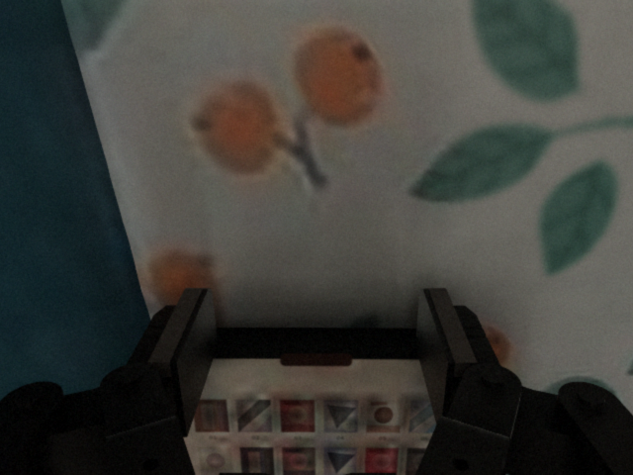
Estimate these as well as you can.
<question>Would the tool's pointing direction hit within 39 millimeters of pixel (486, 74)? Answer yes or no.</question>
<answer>No.</answer>
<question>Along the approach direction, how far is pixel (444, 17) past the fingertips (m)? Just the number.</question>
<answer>0.010</answer>
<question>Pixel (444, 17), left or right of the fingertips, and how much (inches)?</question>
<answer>right by 1.3</answer>
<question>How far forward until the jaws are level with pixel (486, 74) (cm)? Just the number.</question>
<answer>1.0</answer>
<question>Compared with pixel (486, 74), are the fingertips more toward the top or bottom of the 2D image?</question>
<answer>Bottom.</answer>
